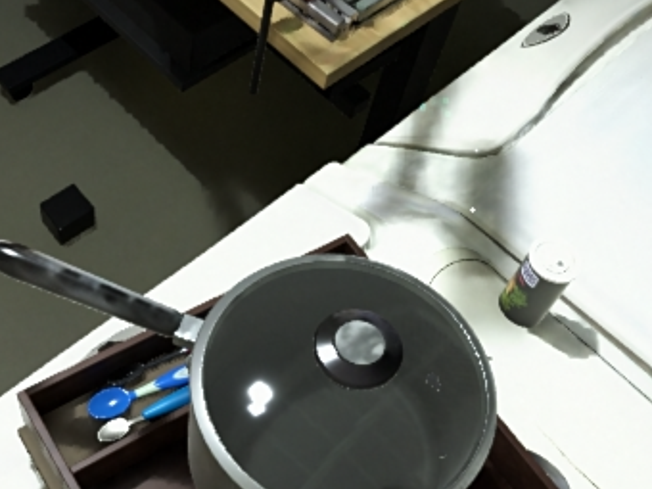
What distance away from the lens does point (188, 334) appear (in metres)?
0.602

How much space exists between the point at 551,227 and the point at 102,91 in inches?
54.57

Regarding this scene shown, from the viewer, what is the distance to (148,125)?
6.715 feet

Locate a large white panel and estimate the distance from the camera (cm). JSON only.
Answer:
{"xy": [560, 31], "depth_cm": 116.5}

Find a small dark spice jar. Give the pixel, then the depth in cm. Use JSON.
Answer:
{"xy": [549, 259], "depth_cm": 78.0}

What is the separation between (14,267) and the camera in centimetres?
58.6

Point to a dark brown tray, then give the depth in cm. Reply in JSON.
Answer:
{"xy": [154, 482], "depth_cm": 70.2}

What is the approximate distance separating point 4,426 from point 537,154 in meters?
0.585

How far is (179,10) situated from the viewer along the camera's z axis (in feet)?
5.028

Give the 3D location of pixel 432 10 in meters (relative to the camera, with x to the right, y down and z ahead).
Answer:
(0.142, -0.315, 1.281)

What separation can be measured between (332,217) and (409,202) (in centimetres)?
7.7

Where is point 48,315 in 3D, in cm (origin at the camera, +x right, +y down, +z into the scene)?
(-52.4, 13.4, 175.3)

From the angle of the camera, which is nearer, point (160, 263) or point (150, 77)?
point (160, 263)

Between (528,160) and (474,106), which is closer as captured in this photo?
(528,160)

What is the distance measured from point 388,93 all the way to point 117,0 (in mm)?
501

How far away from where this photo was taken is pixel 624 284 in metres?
0.912

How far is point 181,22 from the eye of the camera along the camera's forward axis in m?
1.519

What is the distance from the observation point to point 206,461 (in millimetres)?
585

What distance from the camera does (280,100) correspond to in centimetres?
215.9

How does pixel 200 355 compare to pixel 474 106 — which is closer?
pixel 200 355
